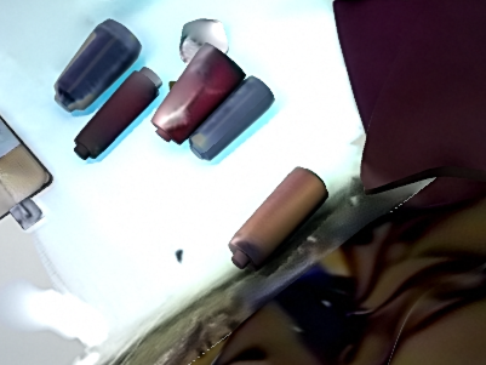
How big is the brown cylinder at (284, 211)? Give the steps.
Physical size ≈ 13.0 cm
Endpoints: (235, 264), (318, 175)
Size in pixels = √((318 − 235)² + (264 − 175)²) = 122 px
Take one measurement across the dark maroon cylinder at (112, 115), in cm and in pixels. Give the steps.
Physical size ≈ 12.8 cm
Endpoints: (75, 153), (156, 73)
Size in pixels = √((156 − 75)² + (153 − 73)²) = 114 px
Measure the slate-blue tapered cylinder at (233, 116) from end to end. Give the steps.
Physical size ≈ 11.1 cm
Endpoints: (195, 155), (265, 84)
Size in pixels = √((265 − 195)² + (155 − 84)²) = 100 px
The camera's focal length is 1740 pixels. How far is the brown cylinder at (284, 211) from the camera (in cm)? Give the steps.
Distance = focal length × physical size ÷ size in pixels = 1740 × 13.0 ÷ 122 = 185.4 cm
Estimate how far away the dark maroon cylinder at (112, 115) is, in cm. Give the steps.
Distance = focal length × physical size ÷ size in pixels = 1740 × 12.8 ÷ 114 = 195.4 cm
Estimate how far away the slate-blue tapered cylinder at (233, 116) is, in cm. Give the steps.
Distance = focal length × physical size ÷ size in pixels = 1740 × 11.1 ÷ 100 = 193.1 cm
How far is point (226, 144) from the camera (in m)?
1.904
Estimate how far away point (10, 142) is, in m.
1.949
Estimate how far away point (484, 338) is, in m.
1.679
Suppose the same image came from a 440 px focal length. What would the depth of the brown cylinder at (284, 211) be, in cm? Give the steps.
Distance = focal length × physical size ÷ size in pixels = 440 × 13.0 ÷ 122 = 46.9 cm
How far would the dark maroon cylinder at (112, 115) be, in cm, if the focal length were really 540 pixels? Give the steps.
Distance = focal length × physical size ÷ size in pixels = 540 × 12.8 ÷ 114 = 60.6 cm
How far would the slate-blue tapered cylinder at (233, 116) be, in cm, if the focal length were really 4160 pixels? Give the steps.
Distance = focal length × physical size ÷ size in pixels = 4160 × 11.1 ÷ 100 = 461.8 cm
